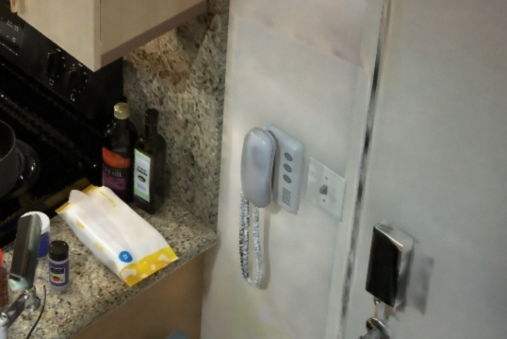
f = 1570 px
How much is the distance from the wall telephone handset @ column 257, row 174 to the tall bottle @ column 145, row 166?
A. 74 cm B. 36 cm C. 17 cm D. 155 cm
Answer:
B.
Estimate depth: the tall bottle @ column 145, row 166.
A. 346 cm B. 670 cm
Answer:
A.
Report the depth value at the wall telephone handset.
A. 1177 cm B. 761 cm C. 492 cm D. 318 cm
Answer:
D.
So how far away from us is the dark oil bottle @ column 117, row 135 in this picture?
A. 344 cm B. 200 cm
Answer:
A.
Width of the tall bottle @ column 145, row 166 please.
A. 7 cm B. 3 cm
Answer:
A.
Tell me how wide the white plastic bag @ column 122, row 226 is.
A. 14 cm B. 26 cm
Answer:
A.
